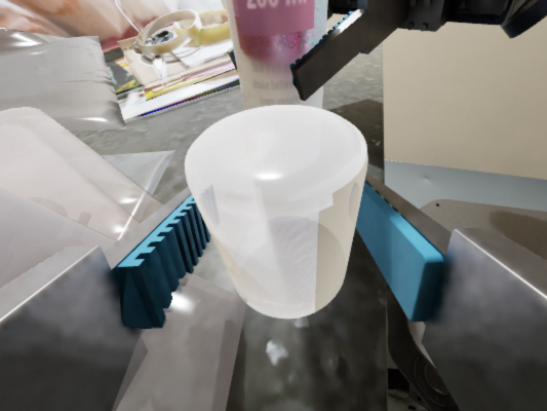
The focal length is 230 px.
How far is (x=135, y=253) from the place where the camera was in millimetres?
46

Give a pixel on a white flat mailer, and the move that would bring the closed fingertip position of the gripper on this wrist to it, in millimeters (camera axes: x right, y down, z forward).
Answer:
[129,110], offset (-159, -101, 172)

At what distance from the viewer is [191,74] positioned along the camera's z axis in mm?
294

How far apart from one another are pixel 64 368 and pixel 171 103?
0.933ft

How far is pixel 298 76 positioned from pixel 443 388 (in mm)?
663

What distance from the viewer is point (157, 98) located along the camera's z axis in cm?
26.9

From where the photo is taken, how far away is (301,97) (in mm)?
121

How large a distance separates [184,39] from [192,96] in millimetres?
98

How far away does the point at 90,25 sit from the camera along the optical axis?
0.378m

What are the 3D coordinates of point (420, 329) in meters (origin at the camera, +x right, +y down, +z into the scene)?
(0.289, 0.242, 0.434)

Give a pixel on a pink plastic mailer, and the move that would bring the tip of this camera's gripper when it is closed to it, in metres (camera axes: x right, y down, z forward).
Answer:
(189, 73), offset (-0.109, -0.165, 0.209)

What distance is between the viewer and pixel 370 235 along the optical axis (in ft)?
0.208

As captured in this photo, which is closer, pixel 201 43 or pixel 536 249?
pixel 201 43

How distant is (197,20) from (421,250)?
1.312 feet

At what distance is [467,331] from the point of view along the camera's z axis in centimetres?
3.3

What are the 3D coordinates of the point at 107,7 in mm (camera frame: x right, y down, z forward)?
(-254, -304, 366)

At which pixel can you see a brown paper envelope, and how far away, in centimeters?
(170, 61), 31.7 centimeters

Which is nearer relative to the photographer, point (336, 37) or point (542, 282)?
point (542, 282)

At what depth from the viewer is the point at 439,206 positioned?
0.644 metres

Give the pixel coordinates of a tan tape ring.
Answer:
(184, 13)

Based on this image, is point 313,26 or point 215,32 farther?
point 215,32
